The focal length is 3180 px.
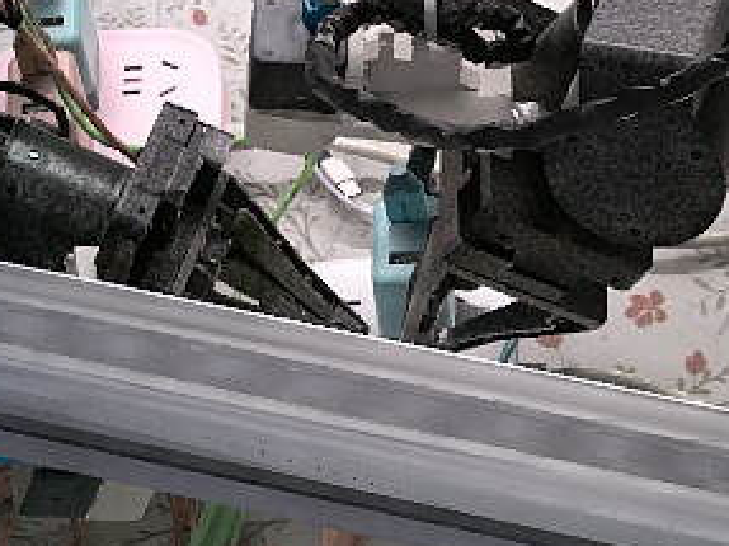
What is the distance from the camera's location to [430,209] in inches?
45.31

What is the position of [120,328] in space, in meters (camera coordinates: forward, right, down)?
(0.644, -0.049, 0.011)

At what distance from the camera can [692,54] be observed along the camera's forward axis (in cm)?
93.3

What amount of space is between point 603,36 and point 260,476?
1.079 ft

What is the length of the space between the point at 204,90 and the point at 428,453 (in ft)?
2.15

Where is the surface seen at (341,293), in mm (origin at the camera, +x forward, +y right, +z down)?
(1191, -9, 8)

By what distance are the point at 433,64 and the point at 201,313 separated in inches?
16.62

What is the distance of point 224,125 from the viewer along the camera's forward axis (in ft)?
4.11

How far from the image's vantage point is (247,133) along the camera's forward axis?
3.499ft

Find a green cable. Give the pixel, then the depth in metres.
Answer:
[207, 544], 1.153 metres

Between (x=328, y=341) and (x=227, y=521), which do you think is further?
(x=227, y=521)

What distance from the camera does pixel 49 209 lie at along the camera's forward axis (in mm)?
1135

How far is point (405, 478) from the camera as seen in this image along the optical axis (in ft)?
2.02

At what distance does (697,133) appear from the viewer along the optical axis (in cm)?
94.2

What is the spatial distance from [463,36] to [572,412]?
0.44 metres

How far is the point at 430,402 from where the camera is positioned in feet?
2.07
